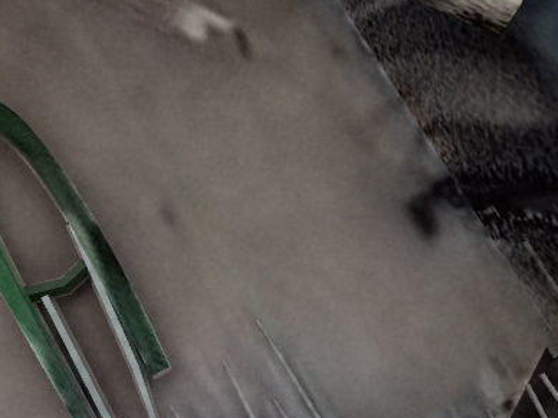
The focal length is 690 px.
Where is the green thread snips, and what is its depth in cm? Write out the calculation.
Location: (92, 240)
Edge pixels: (10, 311), (114, 252)
Apparent span = √((114 - 10)² + (311 - 252)²) = 120 px
Actual span ≈ 2.2 cm
Depth = focal length × actual span / apparent span = 690 × 2.2 / 120 = 12.7 cm
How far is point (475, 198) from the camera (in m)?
0.14
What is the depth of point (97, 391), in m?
0.13
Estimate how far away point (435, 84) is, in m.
0.14
